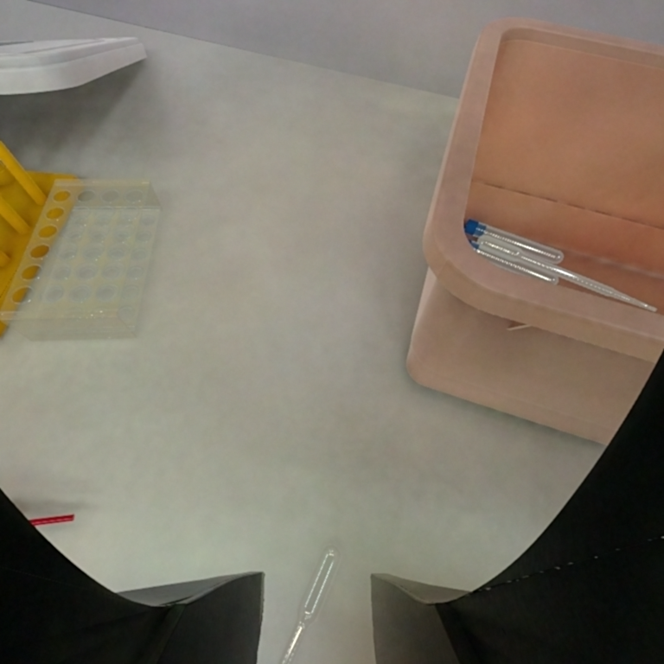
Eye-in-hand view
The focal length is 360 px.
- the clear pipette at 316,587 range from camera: 19 centimeters
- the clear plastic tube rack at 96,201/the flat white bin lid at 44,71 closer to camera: the flat white bin lid
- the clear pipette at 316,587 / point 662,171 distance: 35 centimeters
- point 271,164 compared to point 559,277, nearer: point 559,277
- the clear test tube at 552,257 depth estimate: 31 centimeters
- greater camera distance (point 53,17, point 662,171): point 53,17
